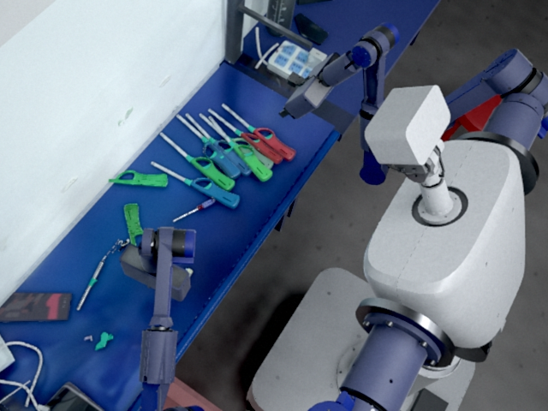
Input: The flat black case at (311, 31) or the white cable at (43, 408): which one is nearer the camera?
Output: white cable
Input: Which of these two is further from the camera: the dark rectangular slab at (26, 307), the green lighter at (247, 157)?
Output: green lighter
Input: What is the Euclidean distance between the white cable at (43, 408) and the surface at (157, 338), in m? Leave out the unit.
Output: 0.44
